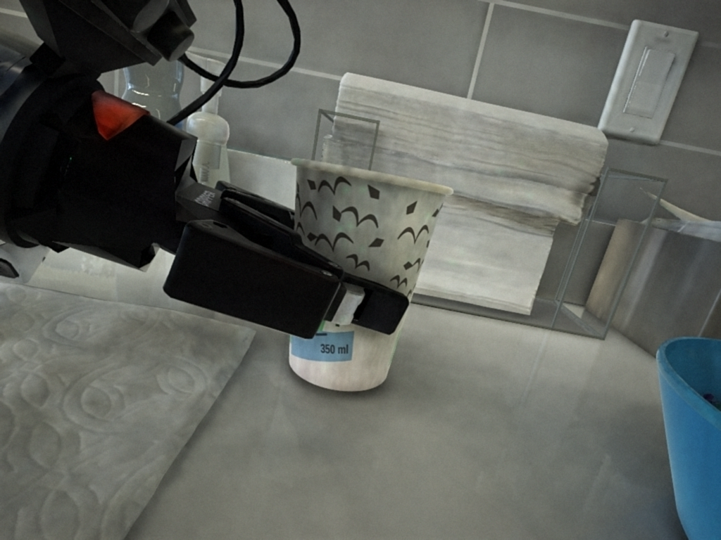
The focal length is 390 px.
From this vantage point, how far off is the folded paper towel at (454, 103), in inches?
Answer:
13.2
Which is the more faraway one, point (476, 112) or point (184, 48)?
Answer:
point (476, 112)
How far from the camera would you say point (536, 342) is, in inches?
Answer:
13.4
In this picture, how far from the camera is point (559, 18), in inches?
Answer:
16.4
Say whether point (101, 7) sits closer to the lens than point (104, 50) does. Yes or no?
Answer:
Yes
